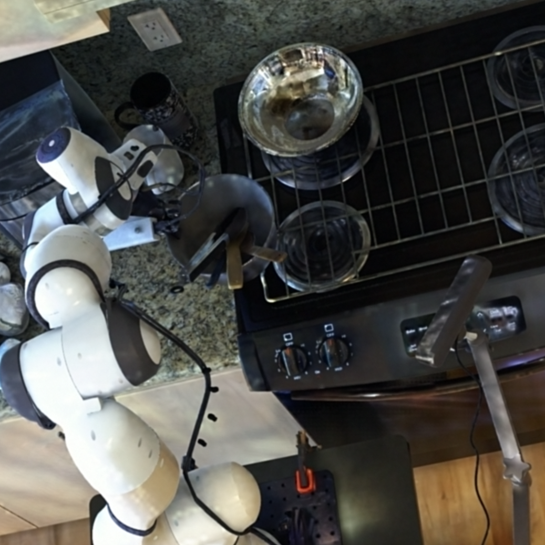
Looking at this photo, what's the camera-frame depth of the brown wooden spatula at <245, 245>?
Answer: 2.36 metres
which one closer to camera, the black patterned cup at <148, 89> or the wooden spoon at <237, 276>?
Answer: The wooden spoon
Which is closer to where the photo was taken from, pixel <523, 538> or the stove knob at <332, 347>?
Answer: Pixel <523, 538>
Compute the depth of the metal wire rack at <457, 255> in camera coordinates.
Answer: 2.36 metres
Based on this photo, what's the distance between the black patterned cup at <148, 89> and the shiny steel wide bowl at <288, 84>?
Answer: 0.27 metres
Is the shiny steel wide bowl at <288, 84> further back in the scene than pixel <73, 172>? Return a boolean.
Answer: True
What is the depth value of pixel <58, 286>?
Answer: 1.77 metres
